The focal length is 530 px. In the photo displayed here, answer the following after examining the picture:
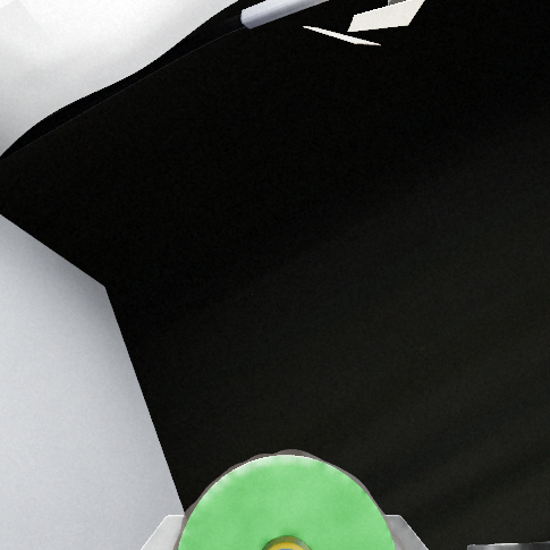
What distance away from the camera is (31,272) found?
2.144 feet

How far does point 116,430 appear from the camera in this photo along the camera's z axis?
643mm

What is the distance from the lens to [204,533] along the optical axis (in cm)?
10.1

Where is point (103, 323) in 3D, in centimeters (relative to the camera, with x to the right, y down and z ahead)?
(-25.5, 7.3, 78.7)

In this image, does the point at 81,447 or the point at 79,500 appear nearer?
the point at 79,500

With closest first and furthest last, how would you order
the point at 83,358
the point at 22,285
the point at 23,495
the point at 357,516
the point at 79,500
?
the point at 357,516, the point at 23,495, the point at 79,500, the point at 22,285, the point at 83,358

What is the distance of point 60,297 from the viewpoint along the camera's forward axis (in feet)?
2.280

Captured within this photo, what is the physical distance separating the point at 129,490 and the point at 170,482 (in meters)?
0.122

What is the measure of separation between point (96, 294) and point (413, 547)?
78.5 cm

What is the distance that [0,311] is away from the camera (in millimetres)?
543

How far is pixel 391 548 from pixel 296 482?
22 mm

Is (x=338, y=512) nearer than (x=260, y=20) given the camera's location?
Yes

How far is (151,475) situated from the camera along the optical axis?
667 millimetres

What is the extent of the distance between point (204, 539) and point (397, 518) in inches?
1.59

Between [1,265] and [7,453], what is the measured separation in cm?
23.8

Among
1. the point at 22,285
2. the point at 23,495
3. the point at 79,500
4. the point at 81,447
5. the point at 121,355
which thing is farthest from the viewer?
the point at 121,355

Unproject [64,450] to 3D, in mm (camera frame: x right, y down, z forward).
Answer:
(-207, 173, 517)

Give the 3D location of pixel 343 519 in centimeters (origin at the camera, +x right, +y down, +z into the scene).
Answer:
(1.3, 4.8, 10.3)

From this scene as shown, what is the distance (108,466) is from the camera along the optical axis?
0.580 metres

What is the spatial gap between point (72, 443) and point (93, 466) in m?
0.037

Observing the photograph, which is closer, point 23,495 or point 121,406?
point 23,495

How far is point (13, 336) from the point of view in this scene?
0.540 metres

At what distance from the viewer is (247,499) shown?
10.5 cm
